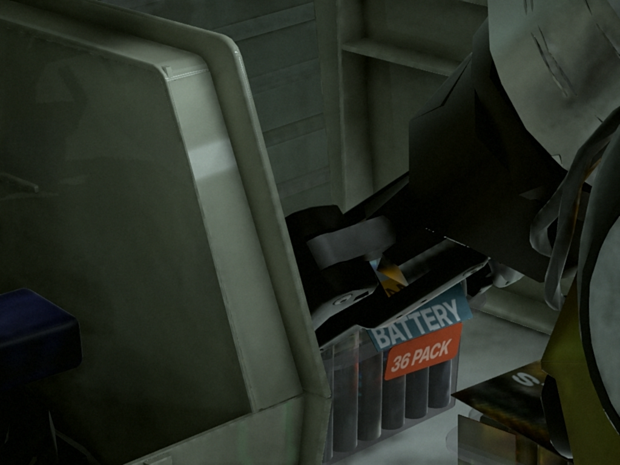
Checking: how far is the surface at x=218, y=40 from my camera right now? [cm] Roughly 50.5 cm
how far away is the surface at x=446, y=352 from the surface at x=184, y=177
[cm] Roughly 16.6 cm
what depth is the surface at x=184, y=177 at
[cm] Roughly 50.6 cm
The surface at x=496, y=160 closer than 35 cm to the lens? No
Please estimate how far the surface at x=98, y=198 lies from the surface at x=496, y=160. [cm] Roughly 10.8 cm
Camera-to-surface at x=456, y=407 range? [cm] Roughly 71.3 cm
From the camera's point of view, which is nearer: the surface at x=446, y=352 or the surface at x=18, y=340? The surface at x=18, y=340
